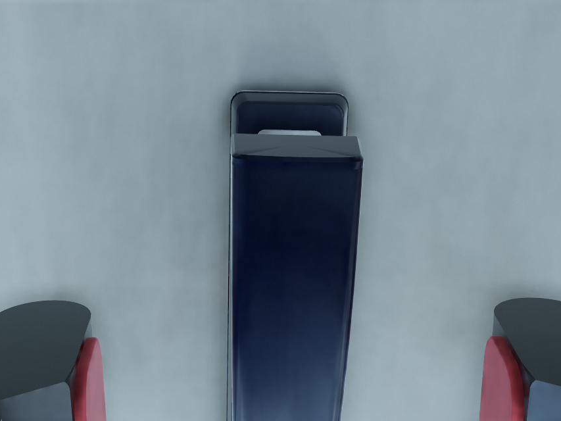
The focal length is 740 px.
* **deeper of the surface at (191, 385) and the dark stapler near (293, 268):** the surface at (191, 385)
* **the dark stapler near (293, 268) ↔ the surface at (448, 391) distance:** 9.6 centimeters
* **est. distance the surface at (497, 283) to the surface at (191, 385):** 9.6 centimeters
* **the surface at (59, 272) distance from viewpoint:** 21.2 centimeters
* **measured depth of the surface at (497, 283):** 21.6 centimeters
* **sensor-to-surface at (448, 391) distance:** 22.5 centimeters
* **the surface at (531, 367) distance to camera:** 16.1 centimeters
